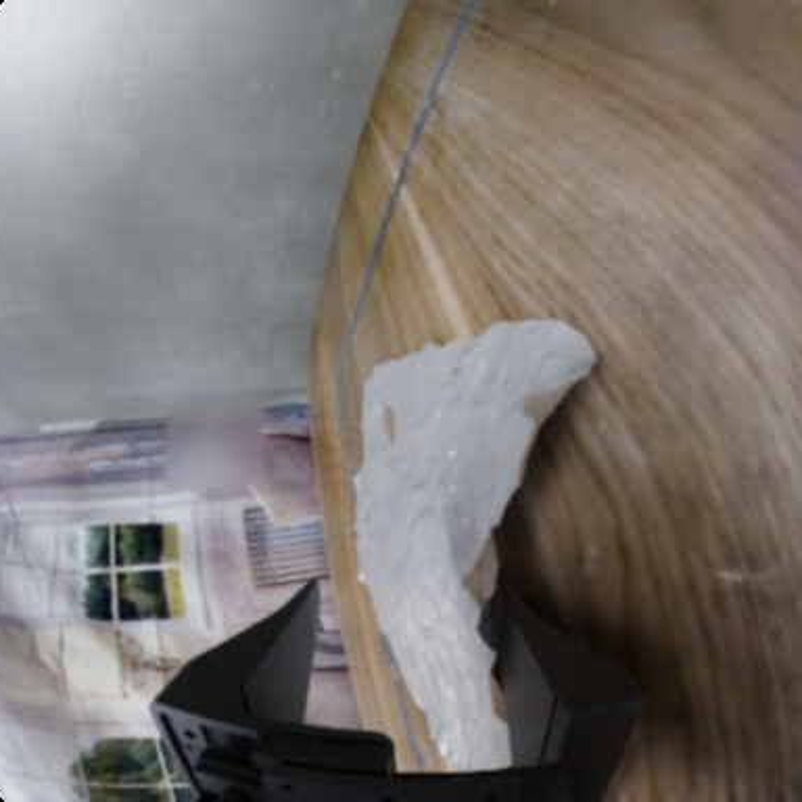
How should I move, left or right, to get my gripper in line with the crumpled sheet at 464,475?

right

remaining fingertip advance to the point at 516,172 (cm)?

1.1 cm

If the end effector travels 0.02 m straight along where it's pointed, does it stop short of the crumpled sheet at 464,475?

yes

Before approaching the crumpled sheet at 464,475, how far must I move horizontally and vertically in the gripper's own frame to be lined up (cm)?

right: 2.7 cm / up: 4.1 cm

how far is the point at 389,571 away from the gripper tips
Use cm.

10.8 cm

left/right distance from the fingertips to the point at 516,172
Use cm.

right: 4.8 cm

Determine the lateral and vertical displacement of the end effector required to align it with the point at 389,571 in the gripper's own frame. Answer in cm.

left: 1.6 cm / down: 3.6 cm

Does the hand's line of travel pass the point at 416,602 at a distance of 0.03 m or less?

no

